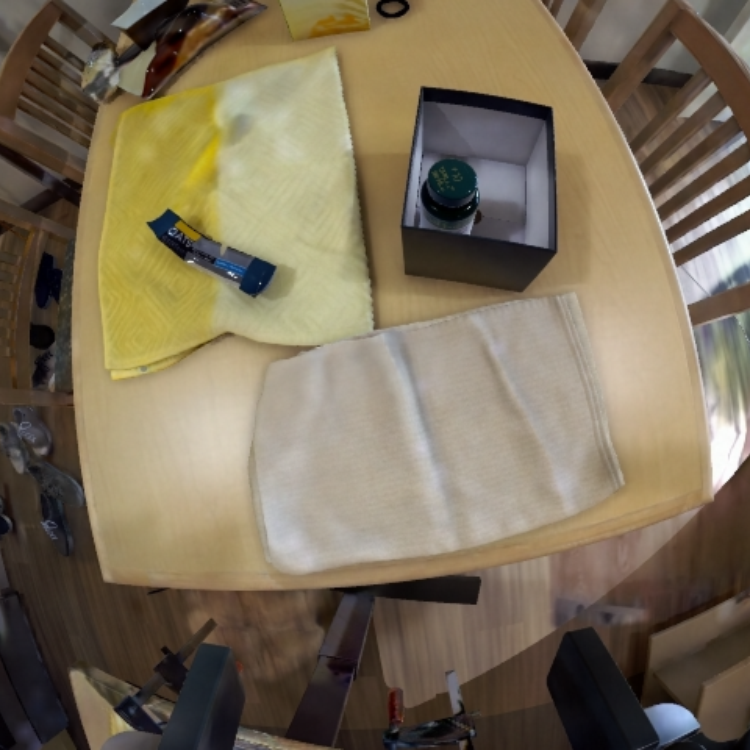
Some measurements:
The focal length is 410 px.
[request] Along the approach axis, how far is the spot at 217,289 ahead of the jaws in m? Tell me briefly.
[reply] Roughly 0.347m ahead of the tips.
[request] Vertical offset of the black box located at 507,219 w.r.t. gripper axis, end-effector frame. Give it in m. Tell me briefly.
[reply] Jog 0.167m up.
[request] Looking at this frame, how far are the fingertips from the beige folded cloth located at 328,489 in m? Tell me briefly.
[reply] About 0.297m.
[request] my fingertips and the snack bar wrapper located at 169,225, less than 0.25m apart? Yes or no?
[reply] no
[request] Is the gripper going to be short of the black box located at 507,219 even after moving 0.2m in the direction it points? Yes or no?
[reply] yes
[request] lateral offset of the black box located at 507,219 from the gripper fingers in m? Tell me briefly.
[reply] I'd say 0.139m to the right.
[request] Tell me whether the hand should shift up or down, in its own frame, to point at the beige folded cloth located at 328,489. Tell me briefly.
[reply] It's down.
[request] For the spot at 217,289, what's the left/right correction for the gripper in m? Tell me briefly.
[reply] Close to 0.161m to the left.
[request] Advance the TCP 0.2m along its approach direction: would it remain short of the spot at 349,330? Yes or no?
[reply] yes
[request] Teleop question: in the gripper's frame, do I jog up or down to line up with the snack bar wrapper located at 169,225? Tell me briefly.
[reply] It's up in the gripper's frame.
